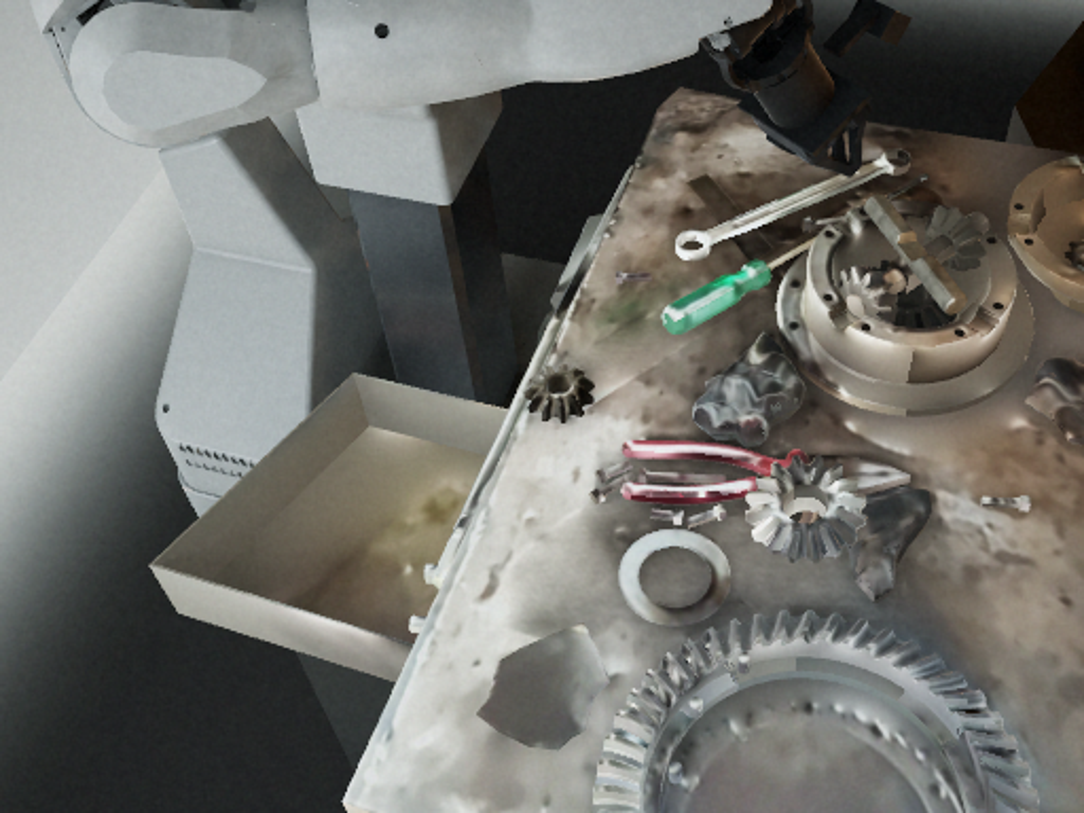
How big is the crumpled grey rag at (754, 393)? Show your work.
Actual size ≈ 9.4 cm
Edges: (709, 435), (789, 361)
Size in pixels = sqrt((789 - 709)^2 + (435 - 361)^2) = 109 px
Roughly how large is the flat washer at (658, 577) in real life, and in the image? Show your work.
Actual size ≈ 8.5 cm
Edges: (618, 577), (730, 577)
Size in pixels = 730 - 618 = 112 px
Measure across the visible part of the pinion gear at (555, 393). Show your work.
Actual size ≈ 5.7 cm
Edges: (523, 393), (590, 393)
Size in pixels = 590 - 523 = 67 px
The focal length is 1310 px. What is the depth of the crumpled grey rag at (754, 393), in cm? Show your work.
Depth = focal length * actual size / size in pixels = 1310 * 9.4 / 109 = 113.0 cm
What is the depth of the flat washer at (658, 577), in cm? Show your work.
Depth = focal length * actual size / size in pixels = 1310 * 8.5 / 112 = 99.4 cm
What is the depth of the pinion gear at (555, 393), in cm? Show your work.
Depth = focal length * actual size / size in pixels = 1310 * 5.7 / 67 = 111.4 cm
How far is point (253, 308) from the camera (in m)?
1.57
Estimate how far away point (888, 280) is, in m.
1.06
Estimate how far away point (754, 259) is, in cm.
116.5
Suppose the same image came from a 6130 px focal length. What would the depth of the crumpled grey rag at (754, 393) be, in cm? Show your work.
Depth = focal length * actual size / size in pixels = 6130 * 9.4 / 109 = 528.6 cm
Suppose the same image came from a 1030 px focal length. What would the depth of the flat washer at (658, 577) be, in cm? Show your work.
Depth = focal length * actual size / size in pixels = 1030 * 8.5 / 112 = 78.2 cm
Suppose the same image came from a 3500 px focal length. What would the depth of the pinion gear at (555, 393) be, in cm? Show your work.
Depth = focal length * actual size / size in pixels = 3500 * 5.7 / 67 = 297.8 cm
